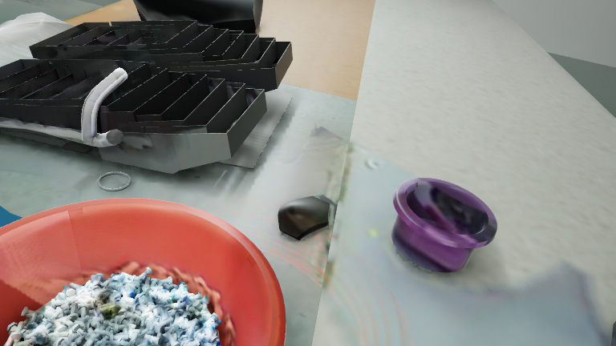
required jaw opening for the purple tub:
95 millimetres
distance the black finned rack @ (233,49) to the purple tub @ (446,221):
399 millimetres
